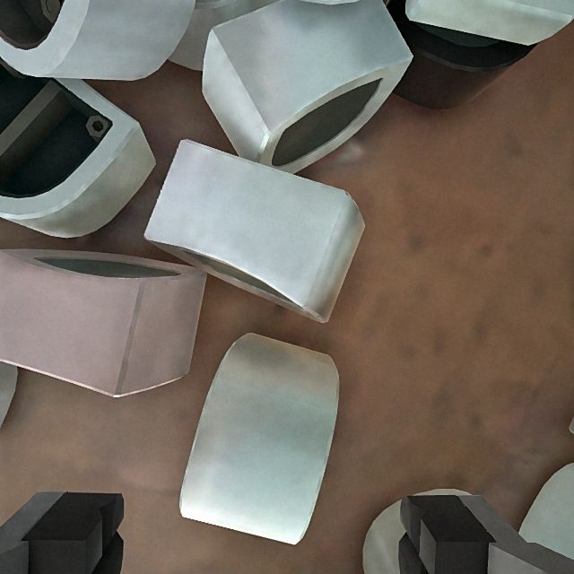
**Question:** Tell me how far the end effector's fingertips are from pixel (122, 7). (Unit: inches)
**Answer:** 4.2 inches

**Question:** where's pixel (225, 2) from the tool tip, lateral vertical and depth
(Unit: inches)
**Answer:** 0.4 inches left, then 4.6 inches up, then 1.0 inches forward

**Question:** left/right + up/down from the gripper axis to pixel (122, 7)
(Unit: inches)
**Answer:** 1.1 inches left, then 4.0 inches up

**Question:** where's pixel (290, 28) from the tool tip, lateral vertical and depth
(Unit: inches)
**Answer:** 0.2 inches right, then 4.1 inches up, then 0.6 inches forward

